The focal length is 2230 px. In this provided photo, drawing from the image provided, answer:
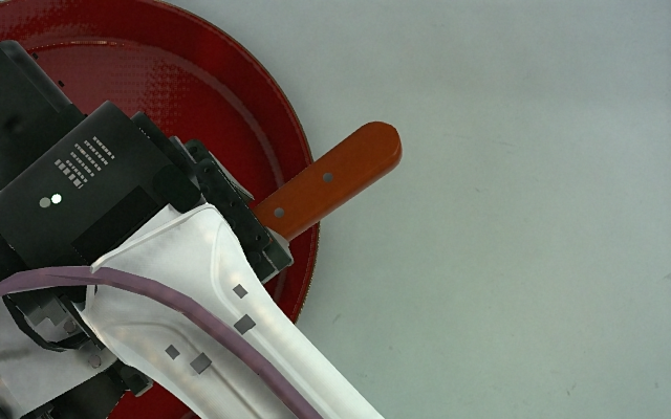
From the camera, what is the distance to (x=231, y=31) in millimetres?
1330

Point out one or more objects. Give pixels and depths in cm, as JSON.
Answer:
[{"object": "metal scraper", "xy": [288, 205], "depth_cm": 112.1}]

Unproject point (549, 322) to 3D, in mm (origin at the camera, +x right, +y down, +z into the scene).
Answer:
(119, 63, 1242)

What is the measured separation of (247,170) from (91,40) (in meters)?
0.130

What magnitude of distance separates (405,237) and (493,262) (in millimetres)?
53

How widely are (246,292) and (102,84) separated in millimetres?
530

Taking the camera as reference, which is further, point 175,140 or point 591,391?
point 591,391

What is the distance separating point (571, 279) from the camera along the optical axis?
49.16 inches

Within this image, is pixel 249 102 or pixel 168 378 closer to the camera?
pixel 168 378

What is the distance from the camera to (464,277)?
4.125 ft

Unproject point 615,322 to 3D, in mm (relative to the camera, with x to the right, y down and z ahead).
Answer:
(155, 62, 1237)

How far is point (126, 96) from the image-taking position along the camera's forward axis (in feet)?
4.331

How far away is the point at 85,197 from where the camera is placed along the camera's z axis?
84.2cm

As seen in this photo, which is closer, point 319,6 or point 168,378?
point 168,378

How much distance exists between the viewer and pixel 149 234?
82.0 cm

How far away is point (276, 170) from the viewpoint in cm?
129.1

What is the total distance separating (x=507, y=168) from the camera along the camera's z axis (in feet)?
4.190

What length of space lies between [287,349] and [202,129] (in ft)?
1.689
